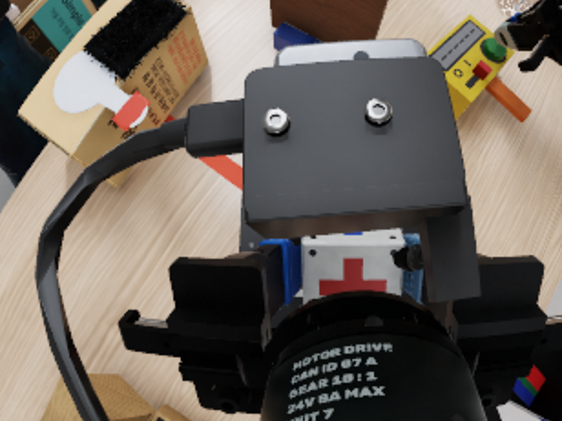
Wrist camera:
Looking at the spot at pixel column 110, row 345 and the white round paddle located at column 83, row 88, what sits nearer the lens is the white round paddle located at column 83, row 88.
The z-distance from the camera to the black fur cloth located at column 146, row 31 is 298mm.
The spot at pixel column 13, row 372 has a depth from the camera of 348mm.
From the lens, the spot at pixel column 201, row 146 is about 83mm away.
